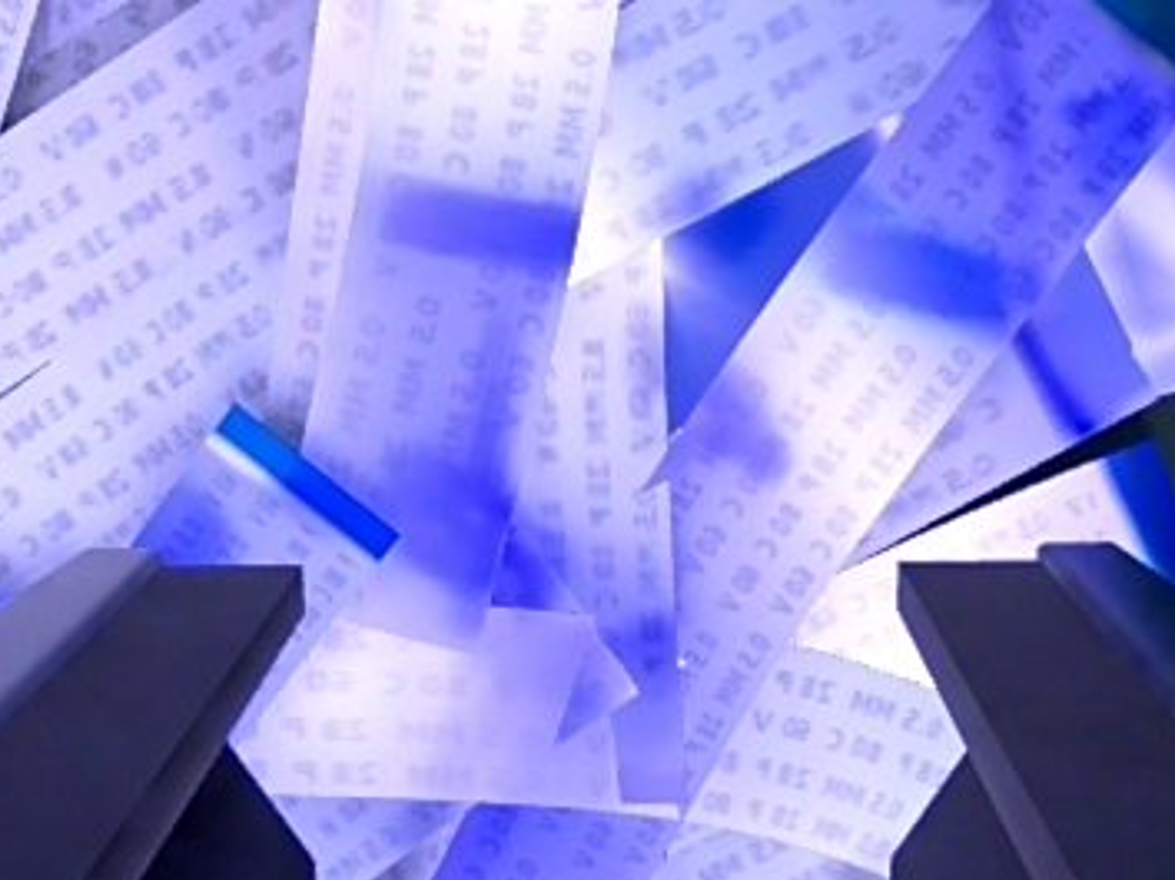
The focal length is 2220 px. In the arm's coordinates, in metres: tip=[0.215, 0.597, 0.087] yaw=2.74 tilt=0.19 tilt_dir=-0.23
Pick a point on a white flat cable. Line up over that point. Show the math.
White flat cable: pixel (290, 383)
Where the gripper would land: (762, 492)
Gap right in the picture ≈ -0.037 m
Gap up in the picture ≈ 0.008 m
Picture right, in the arm's axes = (cos(yaw), sin(yaw)) = (cos(2.74), sin(2.74)) = (-0.920, 0.391)
Picture up, in the arm's axes = (-sin(yaw), cos(yaw)) = (-0.391, -0.920)
Move = gap right * picture right + gap up * picture up = -0.037 * (-0.920, 0.391) + 0.008 * (-0.391, -0.920) = (0.031, -0.022) m
New position = tip + move = (0.215, 0.597) + (0.031, -0.022) = (0.246, 0.575) m
Distance to move = sqrt(0.031^2 + (-0.022)^2) = 0.038 m
Already lined up (within 0.02 m)? 0.038 >= 0.02, so no
